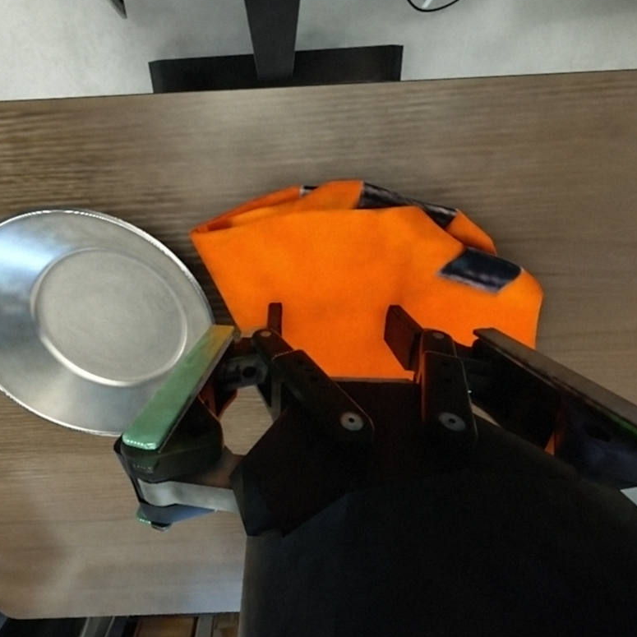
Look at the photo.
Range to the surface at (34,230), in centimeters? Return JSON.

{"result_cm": 11.5}

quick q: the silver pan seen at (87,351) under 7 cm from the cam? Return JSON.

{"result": false}

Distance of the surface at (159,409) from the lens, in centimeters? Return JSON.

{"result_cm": 7.1}

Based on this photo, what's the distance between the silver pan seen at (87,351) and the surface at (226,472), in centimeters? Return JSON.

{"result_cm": 15.5}

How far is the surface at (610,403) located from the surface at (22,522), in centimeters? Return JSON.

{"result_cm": 38.7}

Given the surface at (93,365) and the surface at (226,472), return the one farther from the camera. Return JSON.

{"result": "surface at (93,365)"}

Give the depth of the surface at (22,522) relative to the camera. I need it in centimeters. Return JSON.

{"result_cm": 22.0}

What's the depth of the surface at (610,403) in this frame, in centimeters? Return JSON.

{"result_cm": 9.5}

